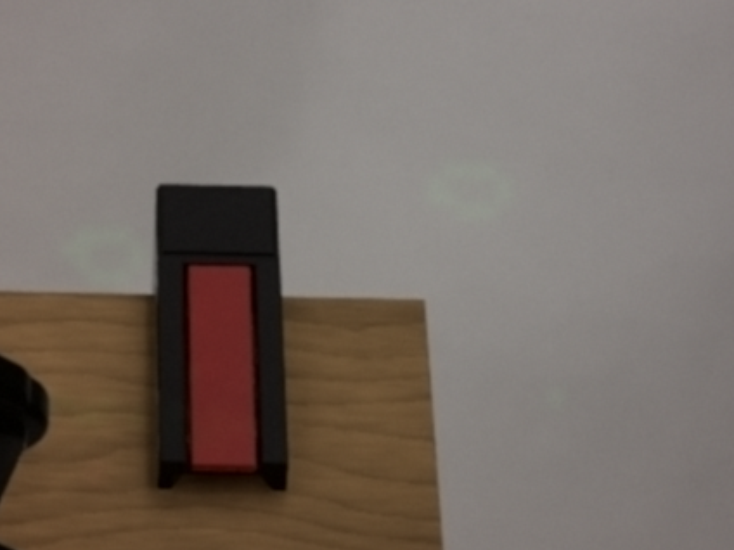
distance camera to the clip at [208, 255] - 55.7 cm
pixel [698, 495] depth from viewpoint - 66.1 cm
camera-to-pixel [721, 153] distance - 71.8 cm
